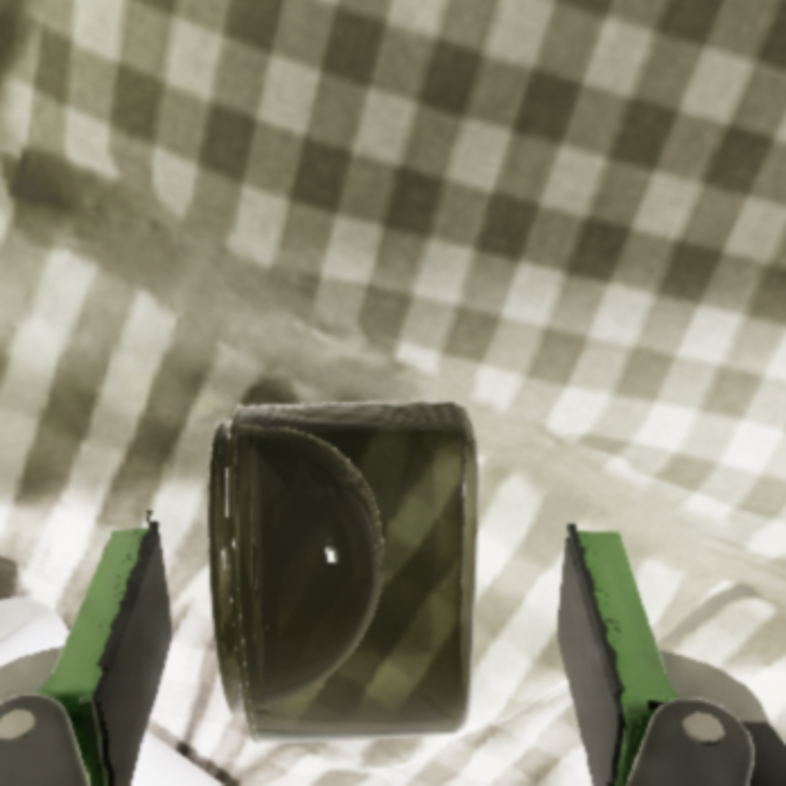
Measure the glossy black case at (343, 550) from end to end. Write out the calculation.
True size ≈ 7.0 cm
Endpoints: (343, 402), (343, 740)
Size in pixels = 740 - 402 = 338 px
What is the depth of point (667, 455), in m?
0.178
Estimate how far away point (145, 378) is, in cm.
18.5
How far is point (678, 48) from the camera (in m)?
0.147
